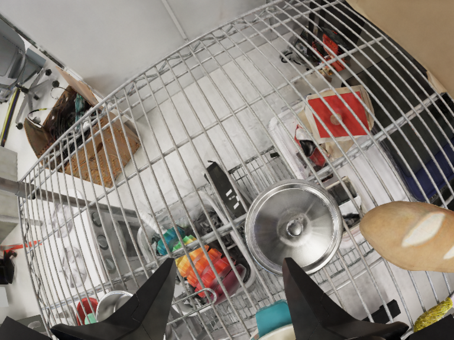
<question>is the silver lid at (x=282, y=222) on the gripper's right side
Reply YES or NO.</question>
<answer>YES</answer>
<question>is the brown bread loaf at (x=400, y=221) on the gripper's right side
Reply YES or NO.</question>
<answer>YES</answer>
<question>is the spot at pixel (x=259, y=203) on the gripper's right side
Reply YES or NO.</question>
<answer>YES</answer>
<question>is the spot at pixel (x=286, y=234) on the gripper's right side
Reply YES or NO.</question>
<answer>YES</answer>
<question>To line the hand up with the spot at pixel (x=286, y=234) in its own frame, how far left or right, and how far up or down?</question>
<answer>To line the gripper up with the spot at pixel (x=286, y=234) in its own frame, it should move 0.056 meters to the right and 0.042 meters down.</answer>
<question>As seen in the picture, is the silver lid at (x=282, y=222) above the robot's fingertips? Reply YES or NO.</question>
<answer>YES.</answer>
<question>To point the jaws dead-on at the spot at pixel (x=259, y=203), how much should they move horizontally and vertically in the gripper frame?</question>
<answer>In gripper coordinates, pointing the fingers straight at the spot at pixel (x=259, y=203) calls for a shift of 0.032 meters to the right and 0.023 meters down.</answer>
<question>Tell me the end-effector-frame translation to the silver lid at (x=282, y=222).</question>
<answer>You'd move 0.053 meters to the right, 0.034 meters down and 0.085 meters forward.</answer>
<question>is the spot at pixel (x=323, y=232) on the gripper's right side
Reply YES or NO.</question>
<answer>YES</answer>
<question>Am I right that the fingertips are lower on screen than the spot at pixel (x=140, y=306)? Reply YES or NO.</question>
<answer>NO.</answer>
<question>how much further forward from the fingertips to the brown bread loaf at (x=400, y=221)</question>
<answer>The brown bread loaf at (x=400, y=221): 0.026 meters.</answer>
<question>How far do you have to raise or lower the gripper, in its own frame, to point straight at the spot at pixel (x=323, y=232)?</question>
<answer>For the arm to point straight at the spot at pixel (x=323, y=232), its up/down shift in the tool frame is 0.038 meters down.</answer>
